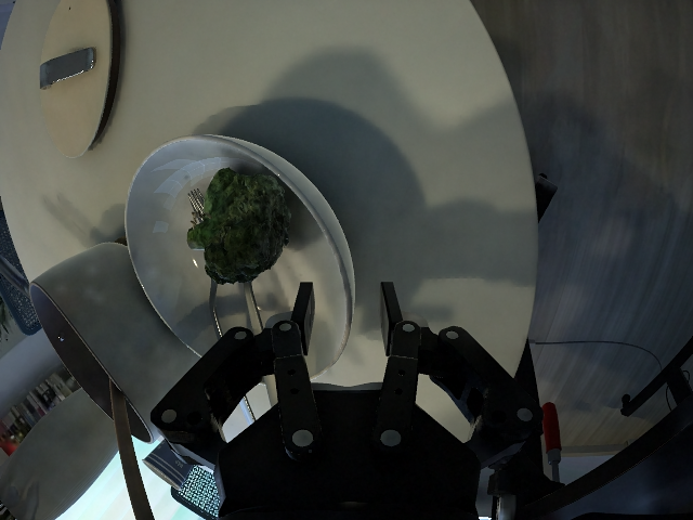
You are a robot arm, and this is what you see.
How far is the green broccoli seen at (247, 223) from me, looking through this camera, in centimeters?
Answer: About 16 centimeters
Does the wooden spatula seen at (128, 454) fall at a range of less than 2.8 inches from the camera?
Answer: Nope
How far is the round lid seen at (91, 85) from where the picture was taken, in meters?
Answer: About 0.19 meters
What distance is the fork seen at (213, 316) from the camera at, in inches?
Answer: About 8 inches
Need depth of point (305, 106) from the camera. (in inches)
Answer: About 7 inches
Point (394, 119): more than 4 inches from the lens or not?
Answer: Yep
